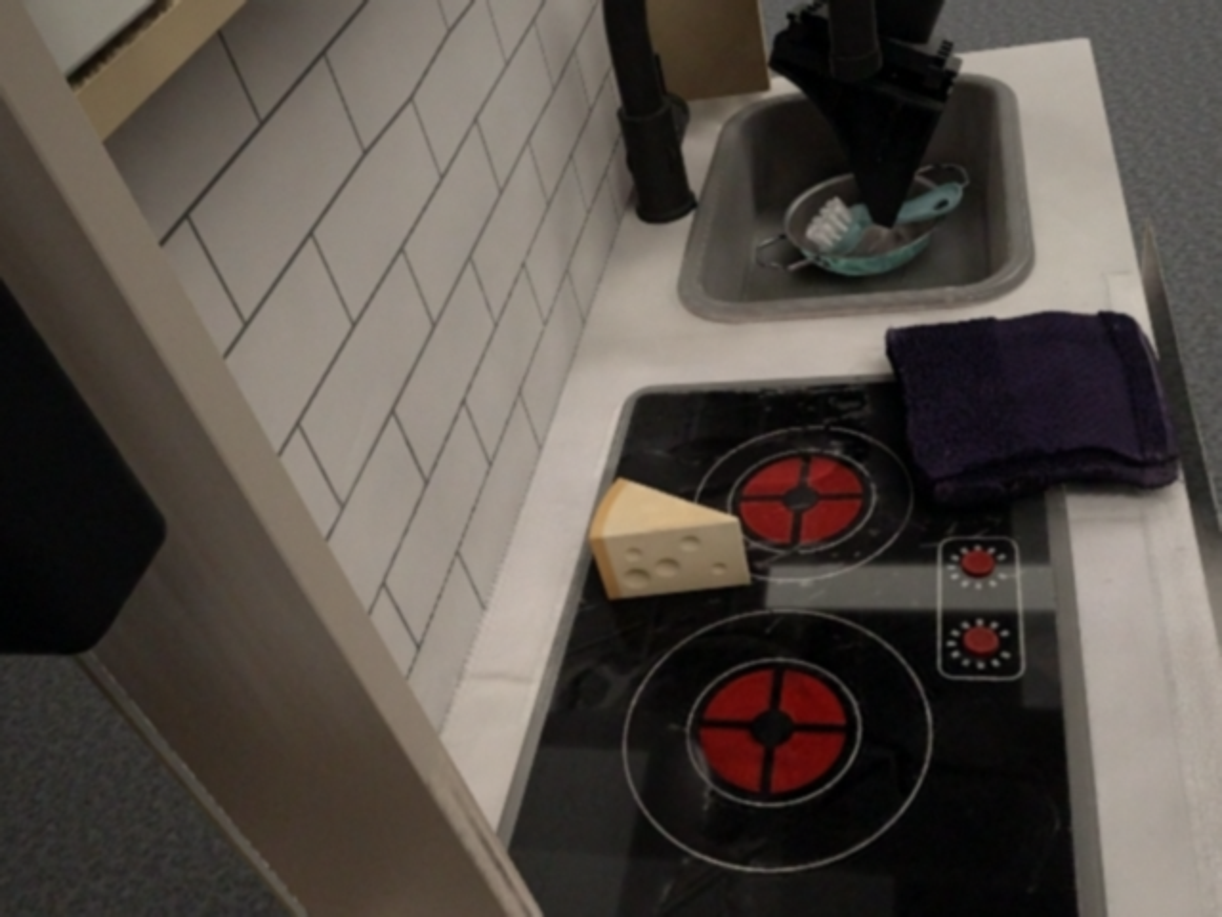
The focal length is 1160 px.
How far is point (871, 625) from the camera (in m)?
0.432
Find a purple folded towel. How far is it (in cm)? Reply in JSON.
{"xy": [1043, 396], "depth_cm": 47.2}
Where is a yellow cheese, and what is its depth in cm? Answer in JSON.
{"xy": [655, 547], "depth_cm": 44.9}
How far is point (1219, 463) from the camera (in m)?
1.290
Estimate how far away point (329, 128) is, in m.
0.383
